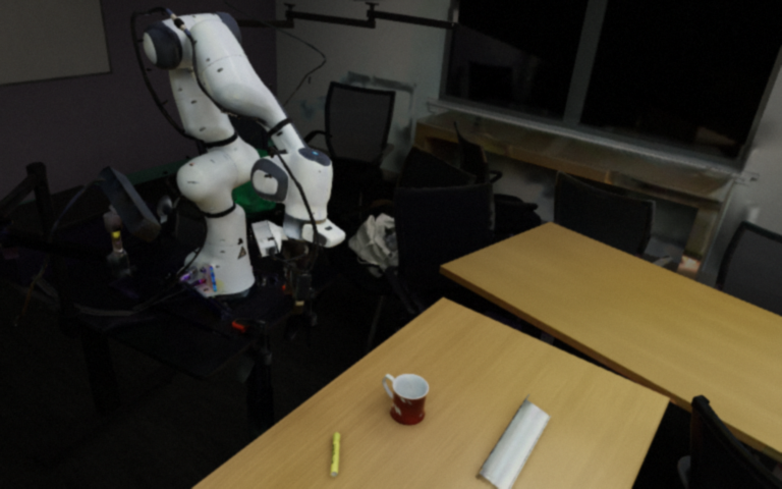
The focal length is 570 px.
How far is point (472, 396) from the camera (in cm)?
154.6
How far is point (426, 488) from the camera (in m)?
1.270
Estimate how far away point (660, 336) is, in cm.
186.1
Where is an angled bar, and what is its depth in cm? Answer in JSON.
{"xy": [519, 437], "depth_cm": 141.2}
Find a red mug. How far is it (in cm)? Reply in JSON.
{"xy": [404, 408], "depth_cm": 141.0}
